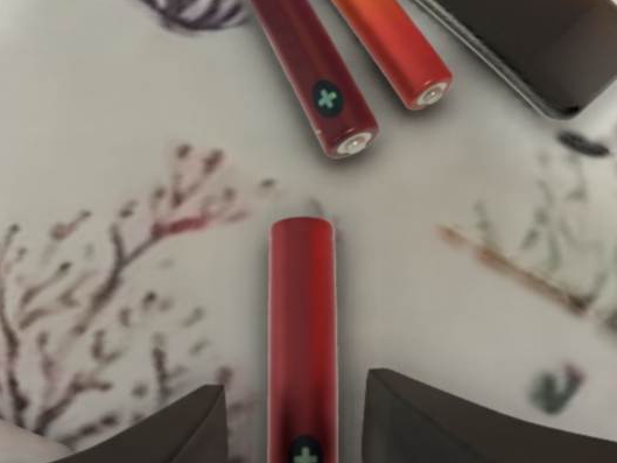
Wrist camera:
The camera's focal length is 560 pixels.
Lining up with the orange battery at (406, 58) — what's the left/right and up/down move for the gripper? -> Right by 20 mm, up by 49 mm.
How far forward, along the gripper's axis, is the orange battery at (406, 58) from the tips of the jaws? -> 32 mm.
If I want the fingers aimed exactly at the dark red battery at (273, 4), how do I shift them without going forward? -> Left by 3 mm, up by 59 mm.
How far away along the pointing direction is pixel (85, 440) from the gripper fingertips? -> 6 mm.
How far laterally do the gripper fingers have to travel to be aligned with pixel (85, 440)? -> Left by 33 mm.
